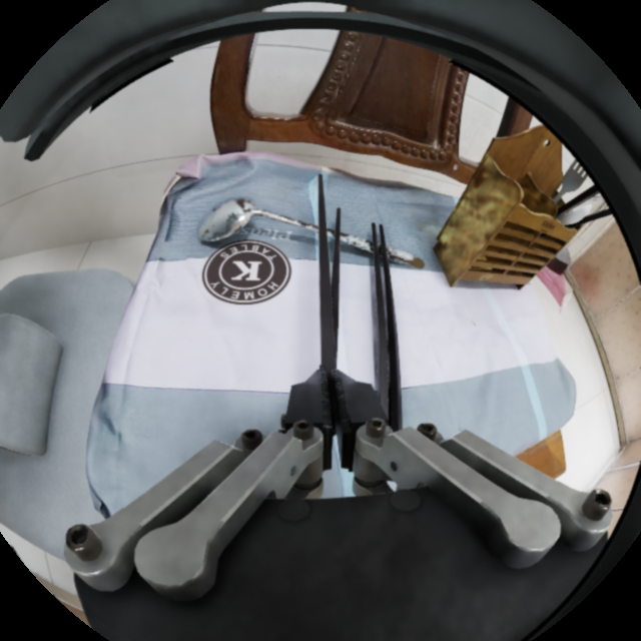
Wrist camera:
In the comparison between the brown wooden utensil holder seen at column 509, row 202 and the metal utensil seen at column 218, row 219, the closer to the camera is the brown wooden utensil holder.
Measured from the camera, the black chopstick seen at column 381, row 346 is 20.4 centimetres away.
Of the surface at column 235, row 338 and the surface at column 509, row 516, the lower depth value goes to the surface at column 509, row 516.
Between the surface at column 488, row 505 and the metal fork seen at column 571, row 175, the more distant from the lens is the metal fork seen at column 571, row 175.
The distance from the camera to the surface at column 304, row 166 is 29.8 centimetres.
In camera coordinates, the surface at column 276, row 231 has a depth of 27.0 centimetres.
